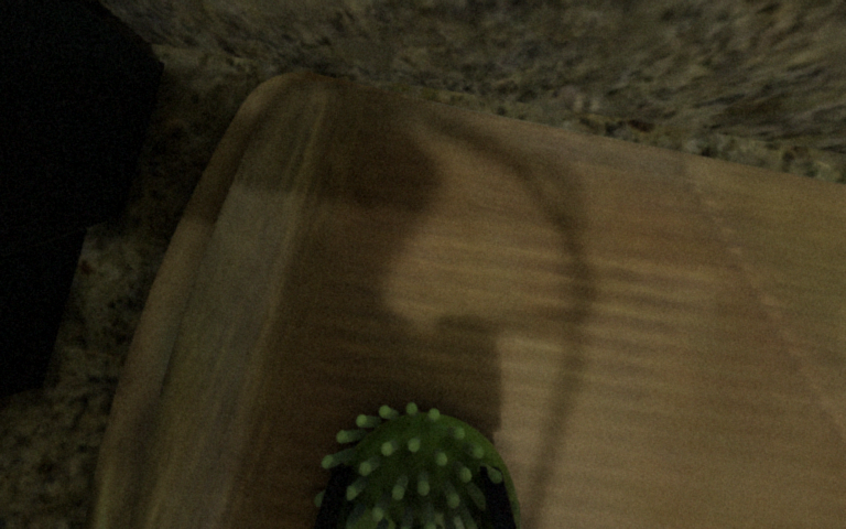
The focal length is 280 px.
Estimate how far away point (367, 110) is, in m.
0.130
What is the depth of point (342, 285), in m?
0.122
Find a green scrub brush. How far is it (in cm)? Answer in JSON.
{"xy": [404, 465], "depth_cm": 9.5}
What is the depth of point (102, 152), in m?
0.144
